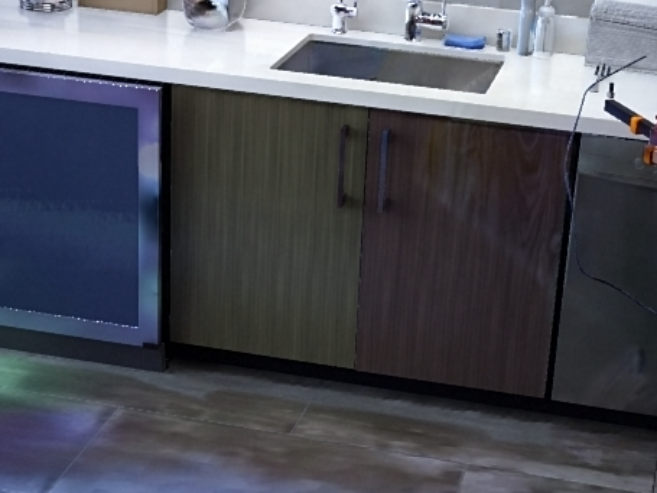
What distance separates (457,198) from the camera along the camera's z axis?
12.178 ft

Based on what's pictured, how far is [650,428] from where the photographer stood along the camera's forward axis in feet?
12.788

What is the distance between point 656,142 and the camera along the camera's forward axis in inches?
114.24

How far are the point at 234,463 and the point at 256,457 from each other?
0.060 m

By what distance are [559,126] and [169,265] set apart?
3.731 ft

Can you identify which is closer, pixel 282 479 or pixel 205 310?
pixel 282 479

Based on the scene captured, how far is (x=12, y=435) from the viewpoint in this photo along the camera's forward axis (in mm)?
3749

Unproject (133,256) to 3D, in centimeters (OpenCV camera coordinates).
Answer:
(-51.5, 2.6, 394.5)

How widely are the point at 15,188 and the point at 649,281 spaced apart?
1673 mm

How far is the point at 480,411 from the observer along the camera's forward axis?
395.7cm

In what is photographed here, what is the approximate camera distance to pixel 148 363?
407.4cm

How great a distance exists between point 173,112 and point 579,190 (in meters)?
1.057

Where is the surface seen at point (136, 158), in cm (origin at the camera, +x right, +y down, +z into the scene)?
(-49.5, -22.8, 384.0)

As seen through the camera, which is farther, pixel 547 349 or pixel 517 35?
pixel 517 35

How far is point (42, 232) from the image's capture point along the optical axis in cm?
398.8

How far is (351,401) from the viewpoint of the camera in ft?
13.069
